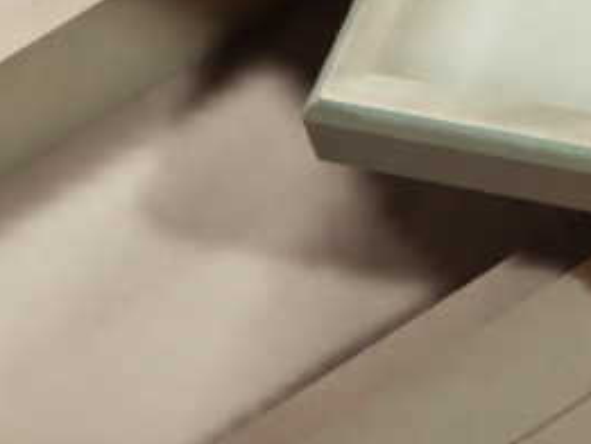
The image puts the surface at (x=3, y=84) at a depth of 28.0 inches.
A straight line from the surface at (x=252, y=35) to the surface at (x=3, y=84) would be 2.3 inches long.
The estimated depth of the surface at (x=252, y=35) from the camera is 29.0 inches.
